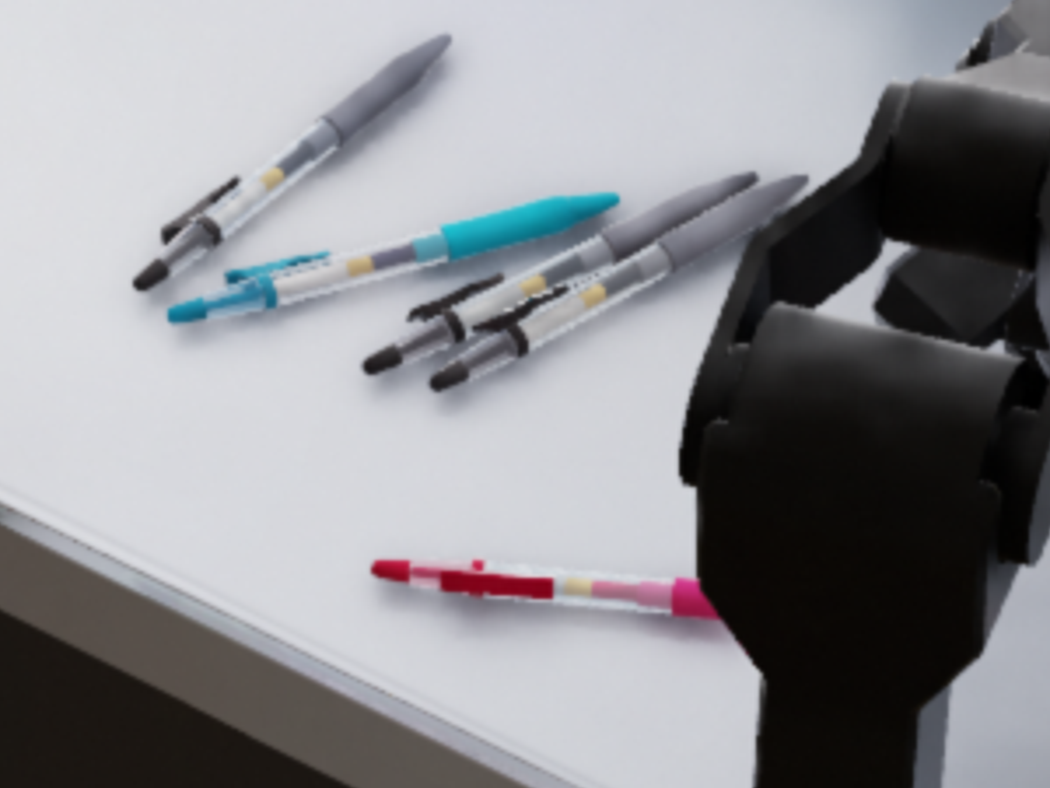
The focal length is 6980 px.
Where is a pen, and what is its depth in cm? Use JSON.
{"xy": [453, 572], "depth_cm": 205.4}
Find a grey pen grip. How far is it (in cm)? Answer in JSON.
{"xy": [624, 239], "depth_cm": 215.4}
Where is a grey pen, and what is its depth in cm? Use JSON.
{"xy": [551, 320], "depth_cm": 213.1}
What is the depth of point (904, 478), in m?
1.562
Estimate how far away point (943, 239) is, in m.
1.629
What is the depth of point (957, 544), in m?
1.565
